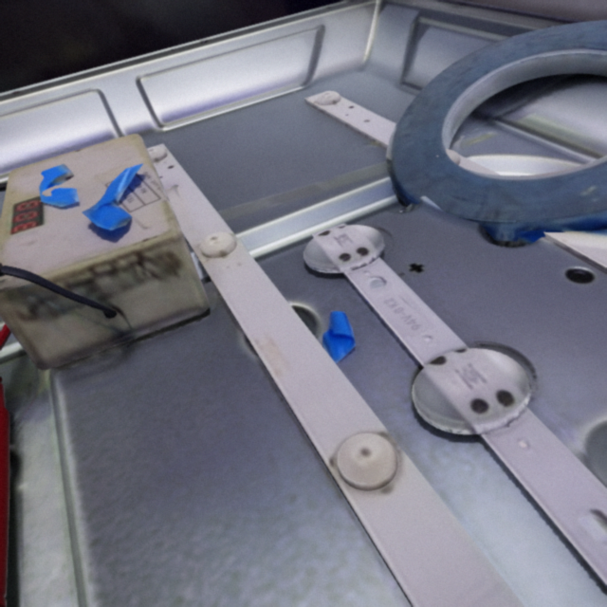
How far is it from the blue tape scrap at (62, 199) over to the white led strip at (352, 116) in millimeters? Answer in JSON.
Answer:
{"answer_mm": 167}
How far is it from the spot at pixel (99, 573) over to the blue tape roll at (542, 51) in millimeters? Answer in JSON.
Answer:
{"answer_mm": 262}
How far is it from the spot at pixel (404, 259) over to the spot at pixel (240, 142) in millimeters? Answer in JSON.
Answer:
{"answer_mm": 143}
